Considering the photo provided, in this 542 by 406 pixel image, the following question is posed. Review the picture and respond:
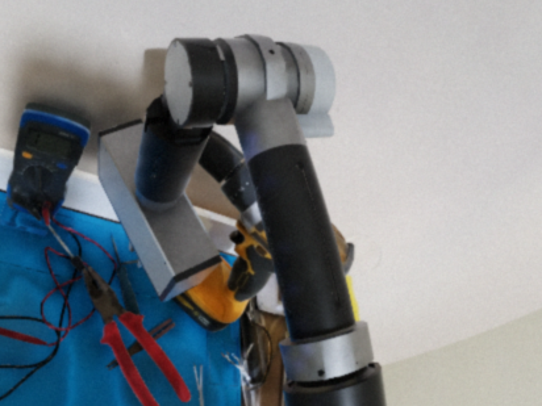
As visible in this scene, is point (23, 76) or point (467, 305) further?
point (467, 305)

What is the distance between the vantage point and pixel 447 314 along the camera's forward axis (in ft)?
3.215

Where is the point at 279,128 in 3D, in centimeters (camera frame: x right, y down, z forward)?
(0.5, -3.8, 19.1)

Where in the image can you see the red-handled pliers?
(100, 298)

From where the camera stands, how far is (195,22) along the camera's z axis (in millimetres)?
285

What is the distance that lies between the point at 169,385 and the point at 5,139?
34.6cm

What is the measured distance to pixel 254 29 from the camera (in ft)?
0.976

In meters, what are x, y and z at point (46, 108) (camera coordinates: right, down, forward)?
(-0.206, -0.098, 0.307)

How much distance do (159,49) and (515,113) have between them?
1.301ft

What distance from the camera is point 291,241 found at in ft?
0.588

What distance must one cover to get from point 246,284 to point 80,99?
26.2cm

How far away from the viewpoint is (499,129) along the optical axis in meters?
0.409

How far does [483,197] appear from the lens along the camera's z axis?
524mm

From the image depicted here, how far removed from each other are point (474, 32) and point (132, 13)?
30.4 cm

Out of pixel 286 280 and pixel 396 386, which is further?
pixel 396 386

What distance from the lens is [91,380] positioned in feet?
1.106

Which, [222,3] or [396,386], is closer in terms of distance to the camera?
[222,3]

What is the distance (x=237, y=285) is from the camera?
1.366ft
